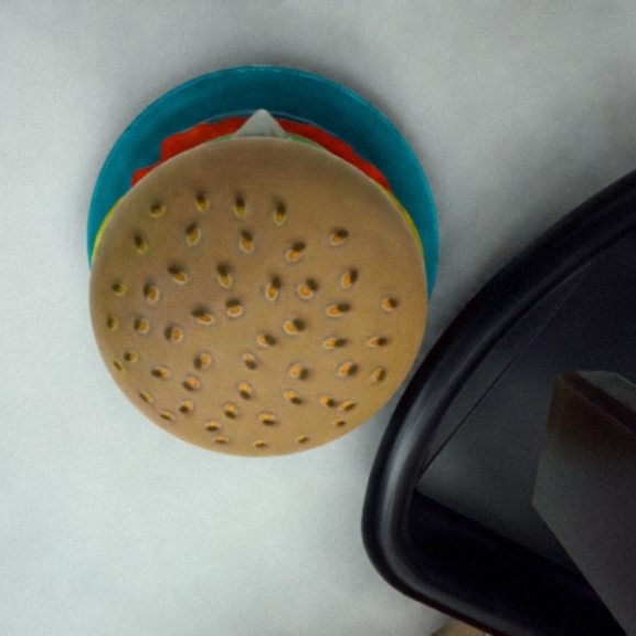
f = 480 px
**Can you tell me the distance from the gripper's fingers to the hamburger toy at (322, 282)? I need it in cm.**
2.3 centimetres

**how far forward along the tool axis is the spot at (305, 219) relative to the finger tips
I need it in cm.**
1.0 centimetres

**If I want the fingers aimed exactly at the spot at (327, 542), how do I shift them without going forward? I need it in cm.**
right: 2.5 centimetres, down: 10.2 centimetres

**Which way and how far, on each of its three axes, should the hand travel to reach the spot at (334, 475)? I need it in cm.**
right: 2.6 centimetres, down: 7.2 centimetres, forward: 7.6 centimetres

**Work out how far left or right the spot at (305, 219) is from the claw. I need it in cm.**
right: 1.2 centimetres

